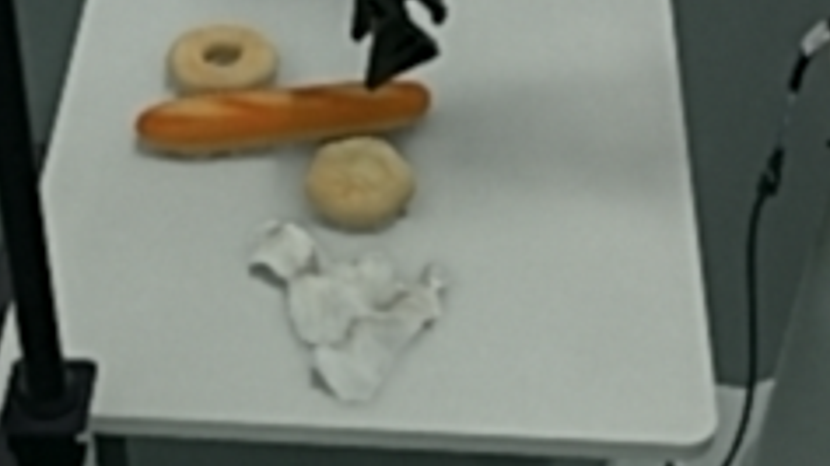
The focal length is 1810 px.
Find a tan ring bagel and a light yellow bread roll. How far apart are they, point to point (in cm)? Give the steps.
Tan ring bagel: pixel (257, 54), depth ≈ 178.3 cm
Light yellow bread roll: pixel (351, 190), depth ≈ 162.8 cm
Gap in the image plane ≈ 17.6 cm
Depth gap = 178.3 - 162.8 = 15.5 cm
Straight-line distance = √(gap in the image plane² + depth gap²) = √(17.6² + 15.5²) = 23.5 cm
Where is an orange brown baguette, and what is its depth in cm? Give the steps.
Pixel: (358, 106)
Edges: (136, 130), (430, 102)
Apparent span = √((430 - 136)² + (130 - 102)²) = 295 px
Physical span ≈ 28.1 cm
Distance = focal length × physical span / apparent span = 1810 × 28.1 / 295 = 172.4 cm
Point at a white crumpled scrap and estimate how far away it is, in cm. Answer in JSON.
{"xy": [355, 327], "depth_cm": 153.9}
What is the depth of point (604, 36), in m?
1.819
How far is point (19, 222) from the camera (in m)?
1.354
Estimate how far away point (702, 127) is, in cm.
289.7
